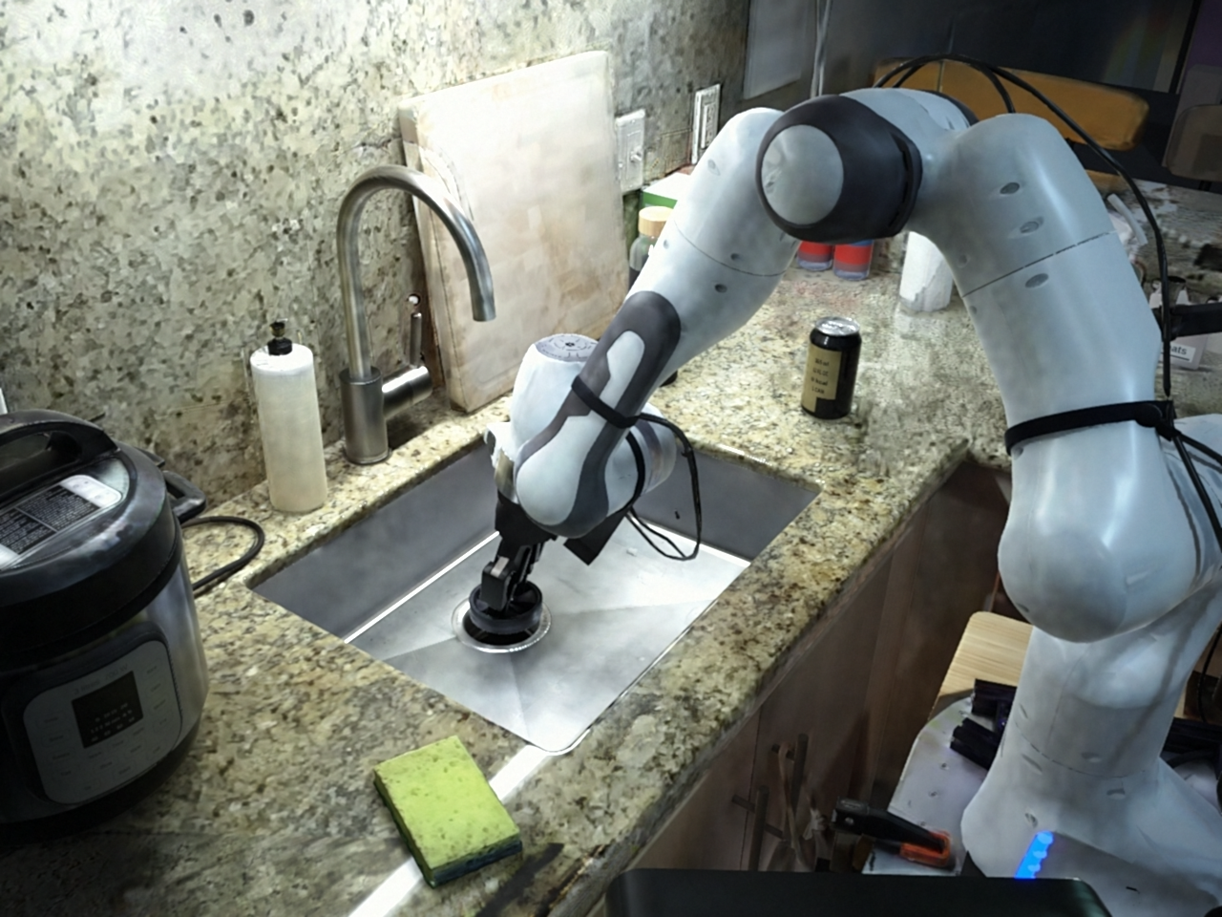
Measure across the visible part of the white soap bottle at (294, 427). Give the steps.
Real size ≈ 6.0 cm
Edge pixels: (260, 432), (319, 424)
Size in the image = √((319 - 260)² + (432 - 424)²) = 60 px
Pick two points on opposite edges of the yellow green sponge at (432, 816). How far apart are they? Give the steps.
Real size ≈ 7.6 cm
Edge pixels: (400, 834), (490, 786)
Size in the image = √((490 - 400)² + (834 - 786)²) = 102 px
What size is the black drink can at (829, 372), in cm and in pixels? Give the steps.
Real size ≈ 13.3 cm
Edge pixels: (823, 422), (838, 316)
Size in the image = √((838 - 823)² + (422 - 316)²) = 107 px
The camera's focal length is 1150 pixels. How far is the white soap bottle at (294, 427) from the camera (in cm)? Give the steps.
Distance = focal length · real size / size in the image = 1150 · 6.0 / 60 = 115.0 cm
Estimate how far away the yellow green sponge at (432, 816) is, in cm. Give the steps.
Distance = focal length · real size / size in the image = 1150 · 7.6 / 102 = 85.7 cm
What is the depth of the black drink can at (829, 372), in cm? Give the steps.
Distance = focal length · real size / size in the image = 1150 · 13.3 / 107 = 142.9 cm
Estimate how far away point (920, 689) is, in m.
1.655
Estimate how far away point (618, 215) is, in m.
1.610
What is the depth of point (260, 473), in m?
1.276
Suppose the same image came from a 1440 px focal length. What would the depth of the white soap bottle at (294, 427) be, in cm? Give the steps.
Distance = focal length · real size / size in the image = 1440 · 6.0 / 60 = 144.0 cm
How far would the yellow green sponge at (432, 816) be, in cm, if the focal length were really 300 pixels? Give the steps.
Distance = focal length · real size / size in the image = 300 · 7.6 / 102 = 22.4 cm
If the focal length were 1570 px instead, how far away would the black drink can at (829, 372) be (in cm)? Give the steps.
Distance = focal length · real size / size in the image = 1570 · 13.3 / 107 = 195.1 cm
